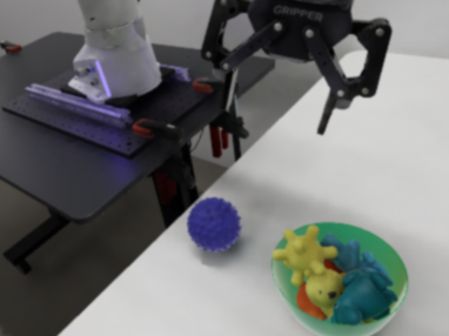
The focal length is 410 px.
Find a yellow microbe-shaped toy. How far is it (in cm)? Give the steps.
Position in the image: (296, 253)
Opposite edges: (283, 231), (322, 275)
Size in pixels = √((322 - 283)² + (275 - 231)²) = 59 px
Real size ≈ 7.5 cm
Distance = focal length × real size / size in pixels = 410 × 7.5 / 59 = 52.1 cm
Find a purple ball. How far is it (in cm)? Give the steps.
Position in the image: (218, 233)
Opposite edges: (202, 200), (226, 250)
Size in pixels = √((226 - 202)² + (250 - 200)²) = 55 px
Real size ≈ 8.3 cm
Distance = focal length × real size / size in pixels = 410 × 8.3 / 55 = 61.9 cm
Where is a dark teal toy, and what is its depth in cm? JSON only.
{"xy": [350, 304], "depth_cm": 45.2}
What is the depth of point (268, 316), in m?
0.550
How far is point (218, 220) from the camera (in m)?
0.607
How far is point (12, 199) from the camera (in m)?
1.929
